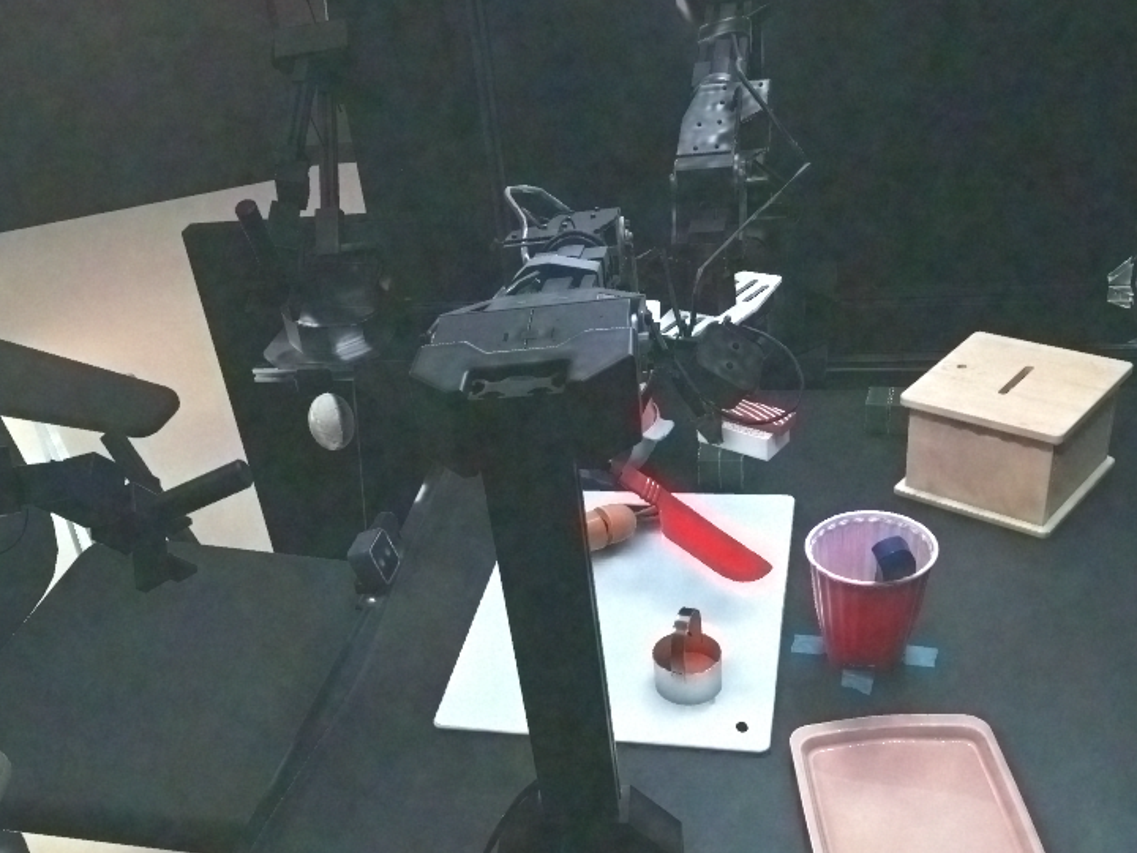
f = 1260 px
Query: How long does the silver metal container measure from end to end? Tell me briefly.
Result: Probably 0.082 metres.
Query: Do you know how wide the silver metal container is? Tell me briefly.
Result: About 0.056 metres.
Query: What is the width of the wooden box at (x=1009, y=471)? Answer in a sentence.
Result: I'd say 0.200 metres.
